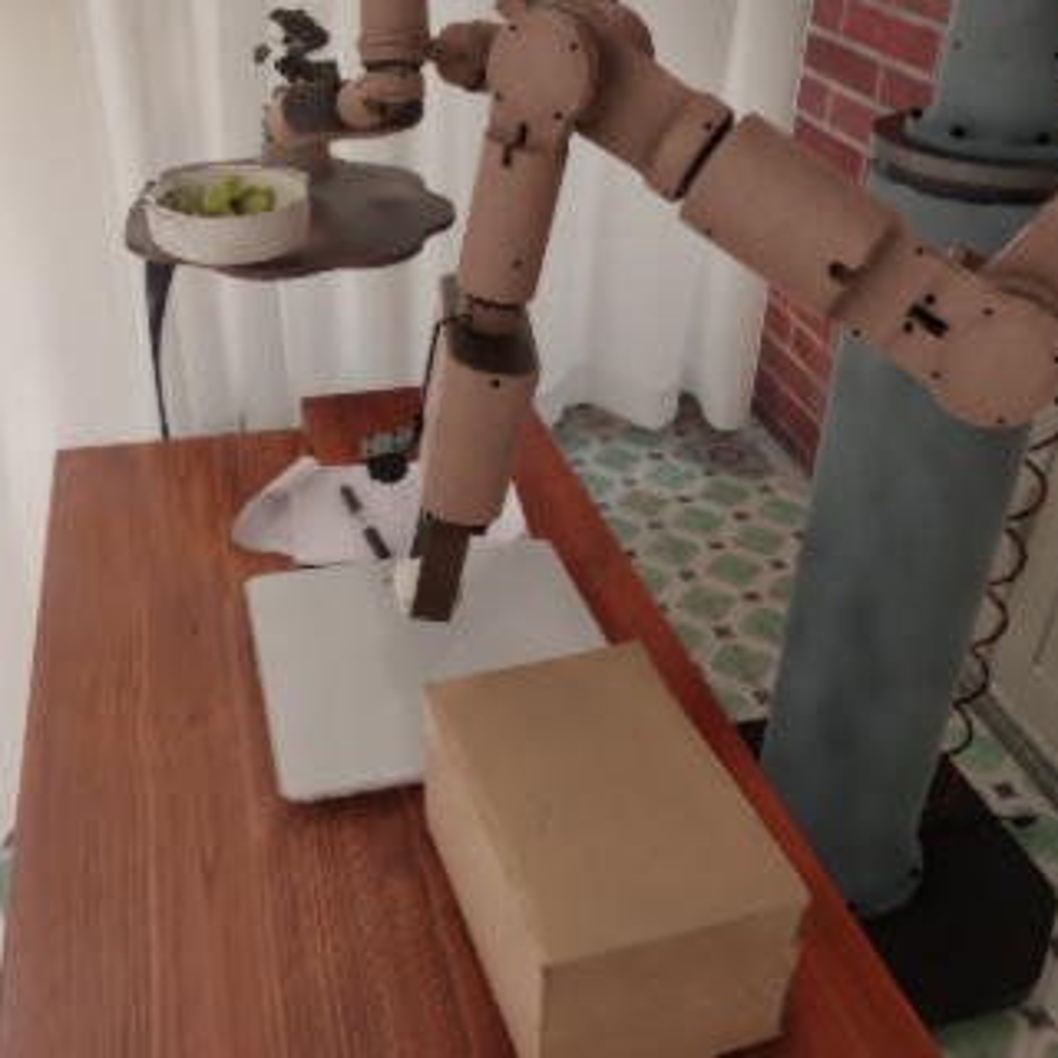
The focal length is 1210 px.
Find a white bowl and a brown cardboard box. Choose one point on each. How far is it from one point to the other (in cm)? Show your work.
White bowl: at (203, 246), depth ~ 121.7 cm
Brown cardboard box: at (590, 824), depth ~ 63.7 cm
Gap in the image plane ~ 55.2 cm
Depth gap = 121.7 - 63.7 = 58.0 cm
Straight-line distance = sqrt(gap in the image plane**2 + depth gap**2) = sqrt(55.2**2 + 58.0**2) = 80.1 cm
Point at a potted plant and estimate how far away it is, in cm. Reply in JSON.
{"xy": [295, 21], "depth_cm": 138.2}
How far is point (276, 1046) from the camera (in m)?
0.66
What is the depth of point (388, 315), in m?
1.85
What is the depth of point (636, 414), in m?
2.09
